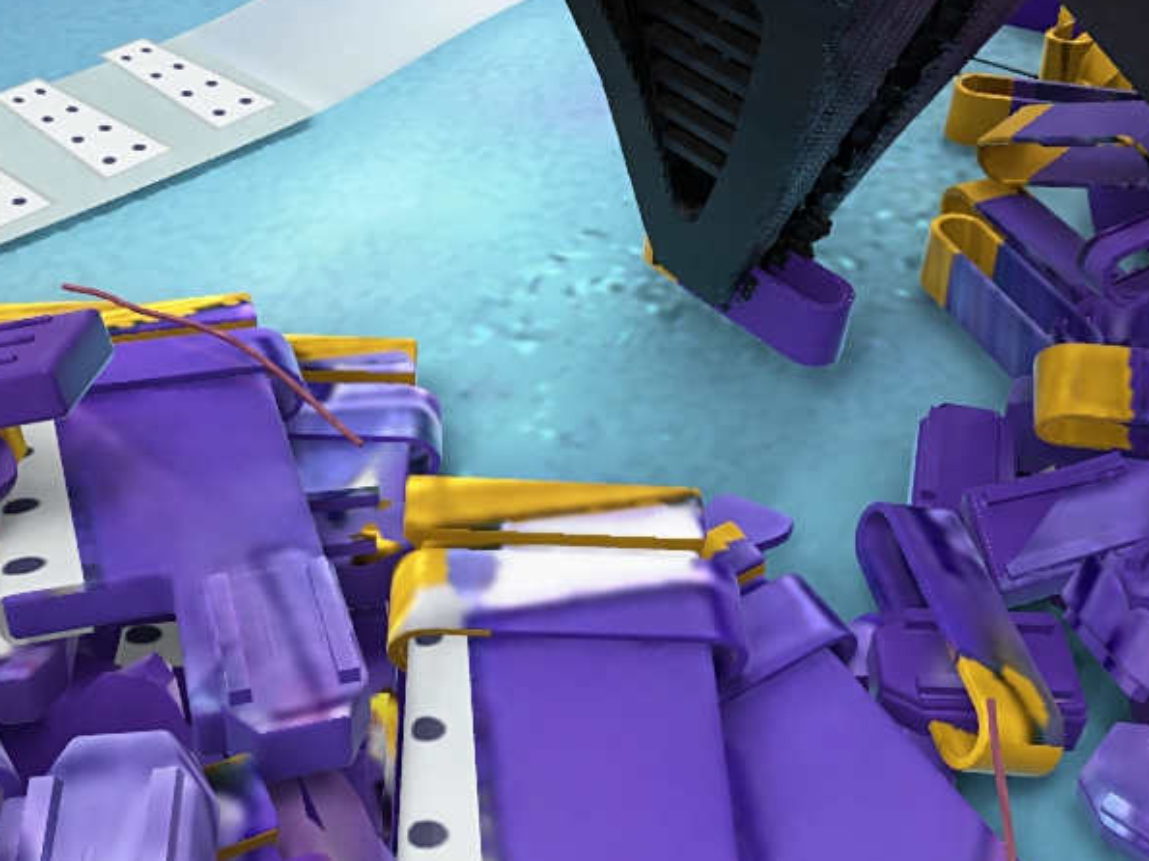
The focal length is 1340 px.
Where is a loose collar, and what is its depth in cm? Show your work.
Position in the image: (991, 294)
Opposite edges: (967, 332), (1032, 267)
Span in pixels = sqrt((1032 - 967)^2 + (332 - 267)^2) = 92 px
Actual span: about 1.4 cm
Depth = focal length * actual span / span in pixels = 1340 * 1.4 / 92 = 20.4 cm
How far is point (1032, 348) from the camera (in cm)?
20.6
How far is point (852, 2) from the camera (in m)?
0.143
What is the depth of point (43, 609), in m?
0.137
